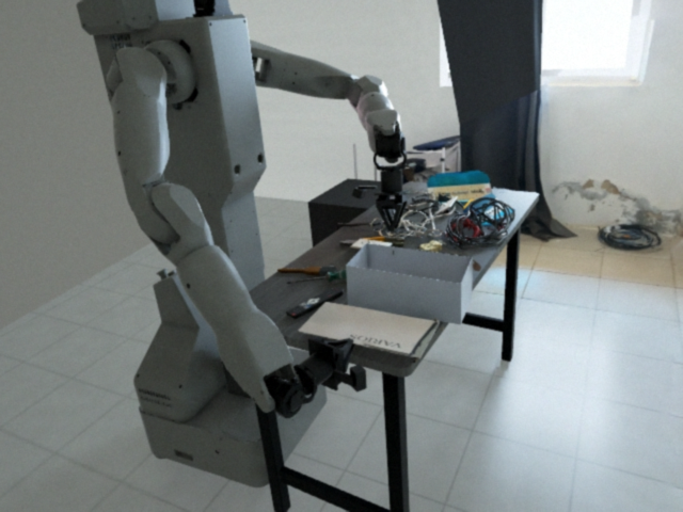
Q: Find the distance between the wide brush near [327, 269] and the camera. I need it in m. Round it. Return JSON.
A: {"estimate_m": 1.6}
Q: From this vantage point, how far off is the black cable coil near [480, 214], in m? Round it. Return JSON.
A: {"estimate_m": 1.8}
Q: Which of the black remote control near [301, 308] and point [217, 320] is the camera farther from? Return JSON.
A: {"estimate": "black remote control near [301, 308]"}
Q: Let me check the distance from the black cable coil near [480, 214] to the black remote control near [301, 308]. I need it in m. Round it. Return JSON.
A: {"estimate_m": 0.7}
